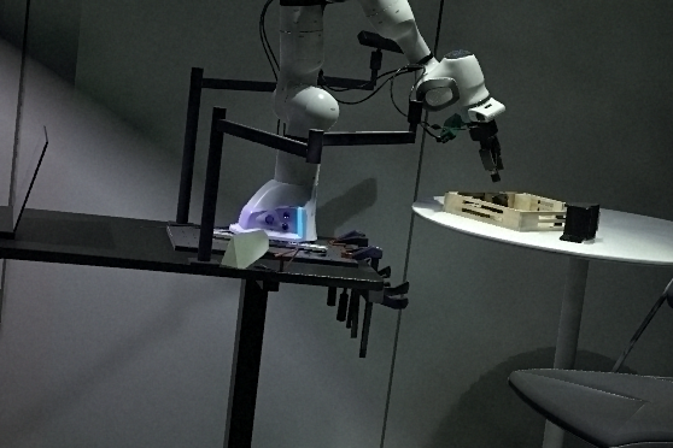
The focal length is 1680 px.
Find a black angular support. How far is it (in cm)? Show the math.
Position in the image: (581, 213)
Edges: (576, 243), (582, 202)
Apparent span = sqrt((582 - 576)^2 + (243 - 202)^2) = 41 px
Actual span: about 10.3 cm
Distance from the camera = focal length * actual span / apparent span = 1680 * 10.3 / 41 = 422.0 cm
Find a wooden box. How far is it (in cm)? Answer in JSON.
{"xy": [528, 218], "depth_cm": 421.0}
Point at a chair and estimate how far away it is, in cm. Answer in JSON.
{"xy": [648, 420], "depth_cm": 360.6}
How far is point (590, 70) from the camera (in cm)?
512.9
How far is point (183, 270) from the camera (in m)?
3.970
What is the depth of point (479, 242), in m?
5.216
